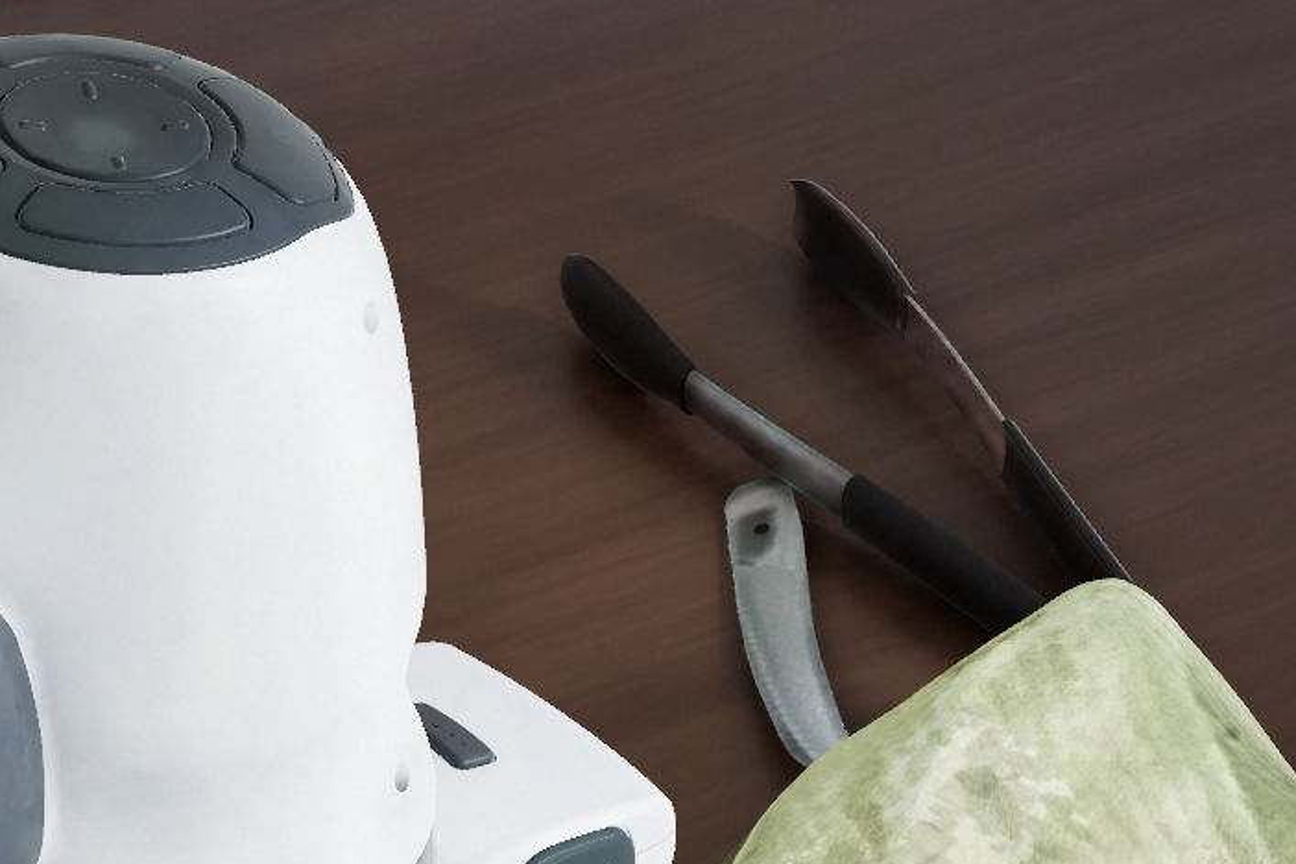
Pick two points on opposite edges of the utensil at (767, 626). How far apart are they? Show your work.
Physical size ≈ 2.1 cm
Edge pixels: (740, 633), (812, 617)
Size in pixels = √((812 − 740)² + (633 − 617)²) = 74 px
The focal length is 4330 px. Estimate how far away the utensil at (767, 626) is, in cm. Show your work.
Distance = focal length × physical size ÷ size in pixels = 4330 × 2.1 ÷ 74 = 122.9 cm
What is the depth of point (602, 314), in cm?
134.2
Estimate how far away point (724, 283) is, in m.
1.397
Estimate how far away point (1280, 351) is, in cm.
135.5
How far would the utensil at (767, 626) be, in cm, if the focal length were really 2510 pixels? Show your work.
Distance = focal length × physical size ÷ size in pixels = 2510 × 2.1 ÷ 74 = 71.2 cm
